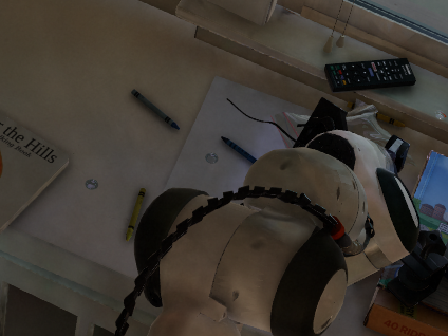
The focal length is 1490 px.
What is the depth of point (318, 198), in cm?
150.0
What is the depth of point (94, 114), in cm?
210.2
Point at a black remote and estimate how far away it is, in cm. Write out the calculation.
Pixel: (366, 76)
Endpoints: (326, 79), (412, 71)
Apparent size = √((412 − 326)² + (79 − 71)²) = 86 px
Physical size ≈ 13.1 cm
Depth = focal length × physical size / apparent size = 1490 × 13.1 / 86 = 227.0 cm
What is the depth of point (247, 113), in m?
2.168
